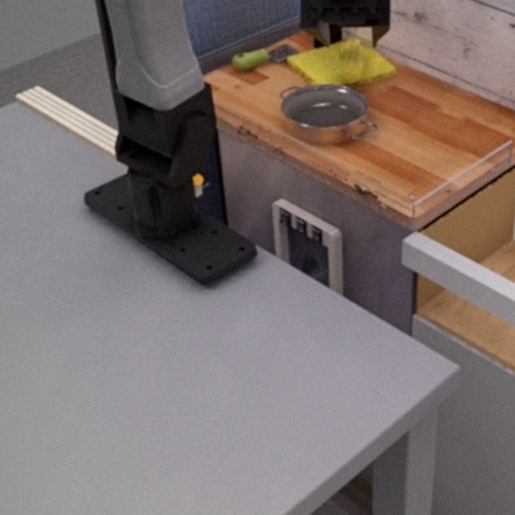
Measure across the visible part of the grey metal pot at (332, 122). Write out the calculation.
Actual size ~ 9.9 cm
Opposite edges: (284, 118), (368, 109)
Size in the image = sqrt((368 - 284)**2 + (118 - 109)**2) = 84 px
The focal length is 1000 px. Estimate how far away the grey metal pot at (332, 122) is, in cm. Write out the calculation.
Depth = focal length * actual size / size in the image = 1000 * 9.9 / 84 = 117.9 cm
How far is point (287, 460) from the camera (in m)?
0.787
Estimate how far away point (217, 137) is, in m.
1.211
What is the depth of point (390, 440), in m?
0.830
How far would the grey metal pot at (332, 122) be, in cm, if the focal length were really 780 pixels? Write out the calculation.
Depth = focal length * actual size / size in the image = 780 * 9.9 / 84 = 91.9 cm
